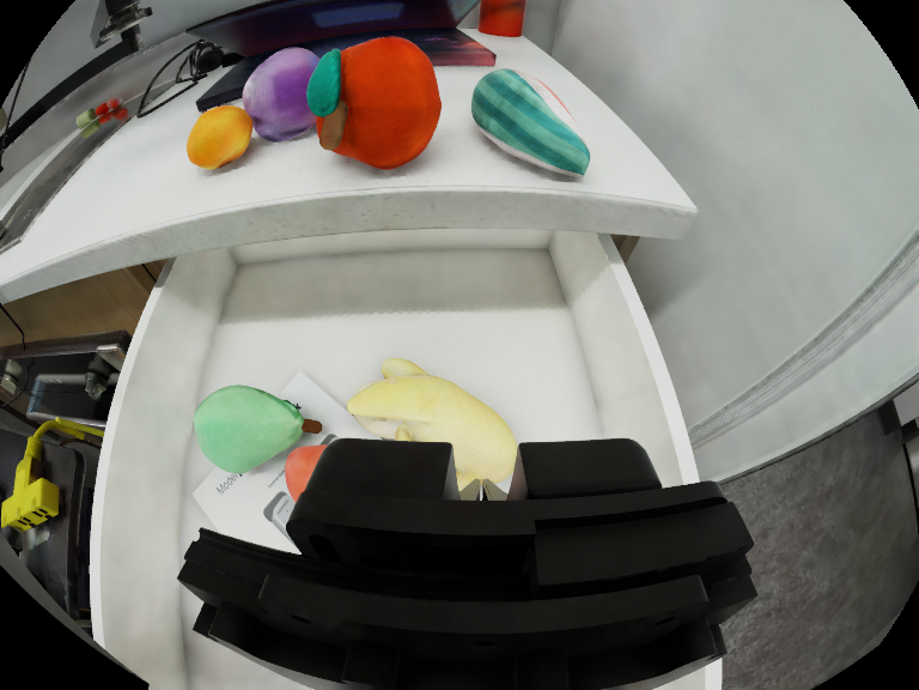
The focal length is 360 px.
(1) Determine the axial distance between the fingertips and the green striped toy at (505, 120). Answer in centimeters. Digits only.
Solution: 11.3
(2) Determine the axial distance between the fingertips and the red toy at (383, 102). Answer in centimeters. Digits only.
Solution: 7.1
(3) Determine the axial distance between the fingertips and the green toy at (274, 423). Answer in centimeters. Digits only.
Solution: 5.8
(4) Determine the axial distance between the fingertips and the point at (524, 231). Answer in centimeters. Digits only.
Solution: 27.5
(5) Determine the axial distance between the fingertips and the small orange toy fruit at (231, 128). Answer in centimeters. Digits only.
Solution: 10.4
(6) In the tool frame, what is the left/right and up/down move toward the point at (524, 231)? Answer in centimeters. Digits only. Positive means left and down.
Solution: -4.6, -6.4
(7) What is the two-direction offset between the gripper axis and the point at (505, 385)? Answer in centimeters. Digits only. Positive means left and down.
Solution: -2.2, 4.1
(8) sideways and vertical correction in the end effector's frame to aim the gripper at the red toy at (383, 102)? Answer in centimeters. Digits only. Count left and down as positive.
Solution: 5.0, -16.6
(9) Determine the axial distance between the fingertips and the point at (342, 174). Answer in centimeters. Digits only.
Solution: 10.0
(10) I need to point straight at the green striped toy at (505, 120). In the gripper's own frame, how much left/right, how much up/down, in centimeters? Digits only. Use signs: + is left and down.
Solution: -1.1, -16.1
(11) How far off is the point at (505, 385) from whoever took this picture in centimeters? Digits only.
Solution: 29.8
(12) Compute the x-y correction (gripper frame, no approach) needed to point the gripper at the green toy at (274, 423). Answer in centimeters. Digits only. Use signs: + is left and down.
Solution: 14.3, 2.4
